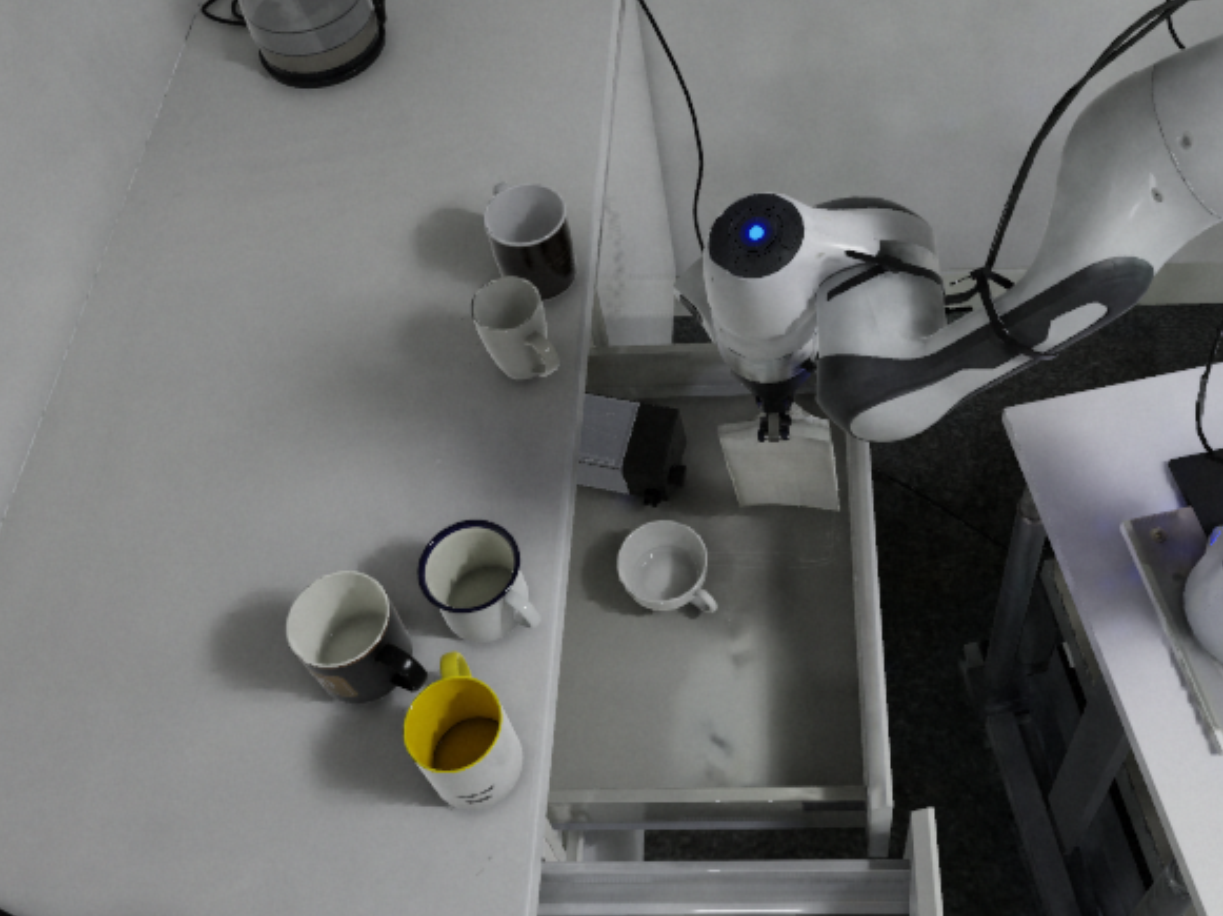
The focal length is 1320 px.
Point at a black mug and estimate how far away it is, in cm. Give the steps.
Position in the image: (325, 615)
Edge pixels: (318, 579), (378, 698)
Size in pixels = sqrt((378 - 318)^2 + (698 - 579)^2) = 133 px
Physical size: about 12.1 cm
Distance = focal length * physical size / size in pixels = 1320 * 12.1 / 133 = 120.1 cm
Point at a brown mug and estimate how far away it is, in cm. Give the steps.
Position in the image: (535, 228)
Edge pixels: (492, 248), (570, 231)
Size in pixels = sqrt((570 - 492)^2 + (248 - 231)^2) = 80 px
Physical size: about 8.3 cm
Distance = focal length * physical size / size in pixels = 1320 * 8.3 / 80 = 137.0 cm
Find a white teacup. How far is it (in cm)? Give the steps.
Position in the image: (676, 563)
Edge pixels: (667, 520), (667, 610)
Size in pixels = 610 - 520 = 90 px
Physical size: about 10.3 cm
Distance = focal length * physical size / size in pixels = 1320 * 10.3 / 90 = 151.1 cm
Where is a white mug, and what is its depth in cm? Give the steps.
Position in the image: (459, 706)
Edge pixels: (419, 767), (501, 705)
Size in pixels = sqrt((501 - 419)^2 + (767 - 705)^2) = 103 px
Physical size: about 8.9 cm
Distance = focal length * physical size / size in pixels = 1320 * 8.9 / 103 = 114.1 cm
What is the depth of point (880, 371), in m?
0.921
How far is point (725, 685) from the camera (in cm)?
138.9
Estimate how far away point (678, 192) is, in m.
2.288
